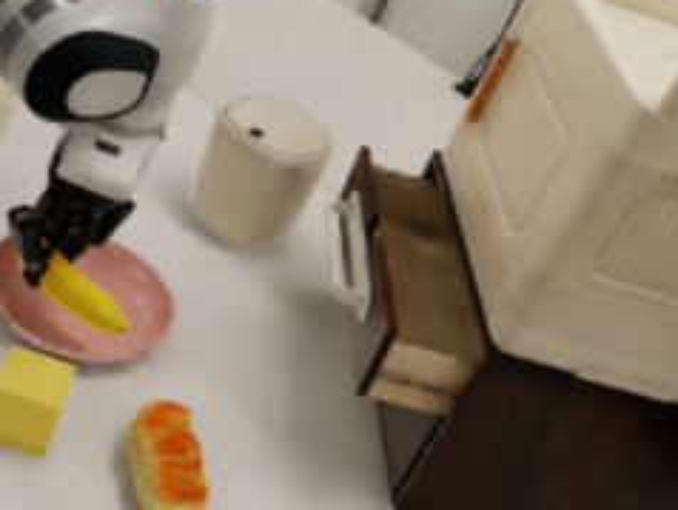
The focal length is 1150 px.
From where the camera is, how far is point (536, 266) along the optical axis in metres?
0.98

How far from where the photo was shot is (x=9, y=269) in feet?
3.79

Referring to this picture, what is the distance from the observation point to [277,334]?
126.3 cm

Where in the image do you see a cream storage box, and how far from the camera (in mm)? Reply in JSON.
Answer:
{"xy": [602, 232], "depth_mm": 945}

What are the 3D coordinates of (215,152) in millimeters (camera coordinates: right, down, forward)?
(-144, -119, 1323)

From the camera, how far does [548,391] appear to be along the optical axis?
1038 mm

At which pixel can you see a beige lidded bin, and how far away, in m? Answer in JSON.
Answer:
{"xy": [243, 163], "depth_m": 1.303}

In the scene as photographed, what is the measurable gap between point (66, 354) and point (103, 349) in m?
0.06

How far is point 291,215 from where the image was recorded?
53.84 inches

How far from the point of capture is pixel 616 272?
97.2 cm

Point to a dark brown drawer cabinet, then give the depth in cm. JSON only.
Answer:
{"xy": [480, 417], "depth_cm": 105.1}

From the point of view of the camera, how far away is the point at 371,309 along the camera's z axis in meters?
1.07

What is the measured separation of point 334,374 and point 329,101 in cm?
65.8

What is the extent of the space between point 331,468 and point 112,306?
26.7cm

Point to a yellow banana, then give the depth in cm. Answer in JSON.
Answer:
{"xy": [58, 286], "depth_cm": 107.3}

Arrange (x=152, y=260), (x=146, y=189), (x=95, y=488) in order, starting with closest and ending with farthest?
(x=95, y=488)
(x=152, y=260)
(x=146, y=189)

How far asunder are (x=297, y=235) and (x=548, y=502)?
48.3cm

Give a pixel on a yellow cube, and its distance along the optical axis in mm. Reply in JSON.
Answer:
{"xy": [9, 408], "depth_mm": 957}

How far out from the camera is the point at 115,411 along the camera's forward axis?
106.9cm

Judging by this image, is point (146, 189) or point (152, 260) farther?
point (146, 189)

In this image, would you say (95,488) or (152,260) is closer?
(95,488)

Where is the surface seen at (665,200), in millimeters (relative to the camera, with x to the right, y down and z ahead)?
(255, -43, 934)
